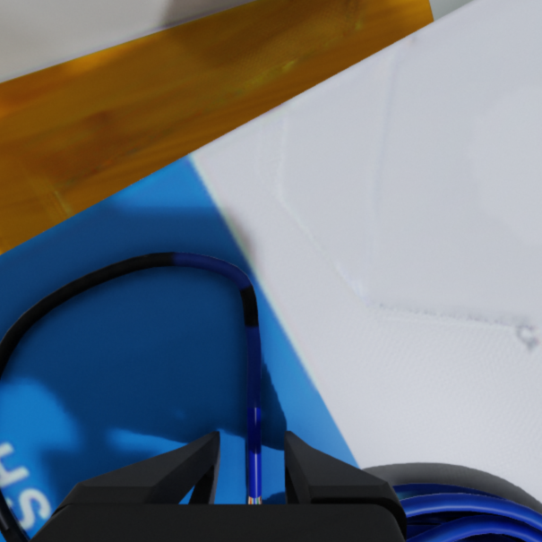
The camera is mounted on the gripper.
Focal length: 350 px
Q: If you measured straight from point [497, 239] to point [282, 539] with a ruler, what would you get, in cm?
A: 13.5
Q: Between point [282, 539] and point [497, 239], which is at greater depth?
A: point [497, 239]
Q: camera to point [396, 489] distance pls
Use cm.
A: 14.8
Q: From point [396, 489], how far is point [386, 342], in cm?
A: 6.4
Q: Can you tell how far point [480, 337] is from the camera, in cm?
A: 14.5
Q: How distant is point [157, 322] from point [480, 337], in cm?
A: 13.7
